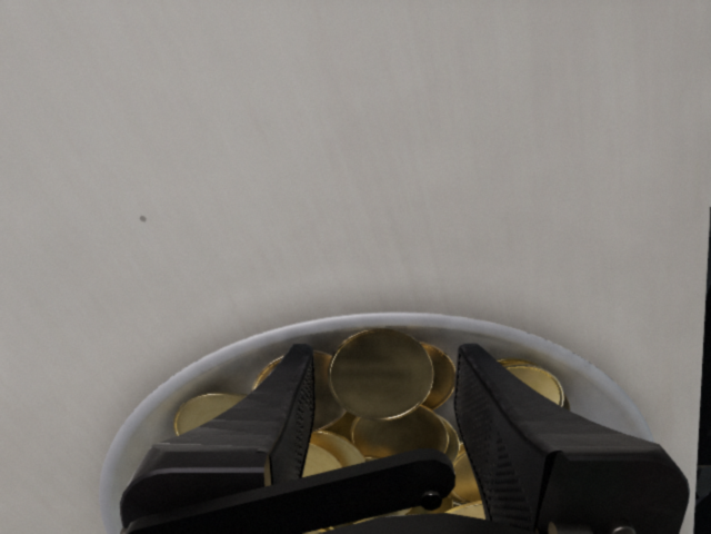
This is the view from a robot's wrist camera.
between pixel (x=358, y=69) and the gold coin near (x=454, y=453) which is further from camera The gold coin near (x=454, y=453)
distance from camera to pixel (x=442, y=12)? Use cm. 11.6 centimetres
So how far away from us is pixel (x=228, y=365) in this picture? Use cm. 16.2 centimetres
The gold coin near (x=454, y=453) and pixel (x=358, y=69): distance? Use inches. 5.1 inches
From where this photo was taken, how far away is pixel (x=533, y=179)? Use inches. 5.4 inches
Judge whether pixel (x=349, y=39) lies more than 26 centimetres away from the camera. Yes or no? No
